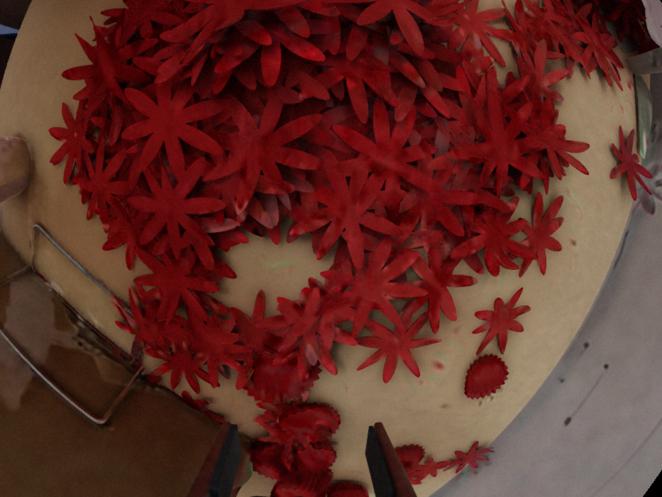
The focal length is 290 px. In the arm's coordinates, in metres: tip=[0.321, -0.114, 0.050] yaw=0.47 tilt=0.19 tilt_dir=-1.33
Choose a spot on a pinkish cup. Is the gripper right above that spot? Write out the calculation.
Pinkish cup: pixel (4, 175)
Going straight down, the gripper lands at: (307, 367)
Offset right in the picture: about -0.233 m
Offset up in the picture: about 0.141 m
Picture right, in the arm's axes = (cos(yaw), sin(yaw)) = (cos(0.47), sin(0.47)) = (0.892, 0.453)
Picture up, in the arm's axes = (-sin(yaw), cos(yaw)) = (-0.453, 0.892)
Move = offset right * picture right + offset up * picture up = -0.233 * (0.892, 0.453) + 0.141 * (-0.453, 0.892) = (-0.272, 0.020) m
New position = tip + move = (0.321, -0.114) + (-0.272, 0.020) = (0.049, -0.094) m
Distance to move = sqrt((-0.272)^2 + 0.020^2) = 0.273 m
Lined up (within 0.02 m)? 0.273 >= 0.02, so no
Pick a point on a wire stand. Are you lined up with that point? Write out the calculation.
Wire stand: pixel (82, 318)
Going straight down, the gripper lands at: (307, 367)
Offset right in the picture: about -0.190 m
Offset up in the picture: about 0.015 m
Picture right, in the arm's axes = (cos(yaw), sin(yaw)) = (cos(0.47), sin(0.47)) = (0.892, 0.453)
Picture up, in the arm's axes = (-sin(yaw), cos(yaw)) = (-0.453, 0.892)
Move = offset right * picture right + offset up * picture up = -0.190 * (0.892, 0.453) + 0.015 * (-0.453, 0.892) = (-0.176, -0.073) m
New position = tip + move = (0.321, -0.114) + (-0.176, -0.073) = (0.145, -0.187) m
Distance to move = sqrt((-0.176)^2 + (-0.073)^2) = 0.191 m
Lined up (within 0.02 m)? 0.191 >= 0.02, so no
